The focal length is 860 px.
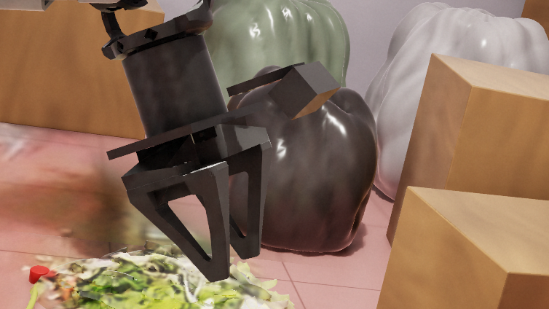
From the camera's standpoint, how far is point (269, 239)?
2.104 meters

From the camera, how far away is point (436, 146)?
2037mm

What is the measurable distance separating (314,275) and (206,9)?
1.522 metres

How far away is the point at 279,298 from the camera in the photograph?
5.766 ft

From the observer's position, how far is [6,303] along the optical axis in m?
1.615

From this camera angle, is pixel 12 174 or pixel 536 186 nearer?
pixel 536 186

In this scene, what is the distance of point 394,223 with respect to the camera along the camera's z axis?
231.4 centimetres

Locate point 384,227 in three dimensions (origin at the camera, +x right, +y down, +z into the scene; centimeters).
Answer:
(31.3, 20.8, 245.4)

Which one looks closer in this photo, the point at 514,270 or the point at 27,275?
the point at 514,270

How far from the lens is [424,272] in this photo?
5.136ft

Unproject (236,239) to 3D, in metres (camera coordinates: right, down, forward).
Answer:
(-0.027, 0.060, 0.607)

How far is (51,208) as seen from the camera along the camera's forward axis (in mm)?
2099

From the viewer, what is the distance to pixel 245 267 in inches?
74.05

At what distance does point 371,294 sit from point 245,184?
15.71 inches

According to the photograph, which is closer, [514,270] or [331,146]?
[514,270]

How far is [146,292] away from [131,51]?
1128 millimetres

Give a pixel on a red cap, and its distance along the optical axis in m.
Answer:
[37, 269], 1.718 m

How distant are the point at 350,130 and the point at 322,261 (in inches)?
13.12
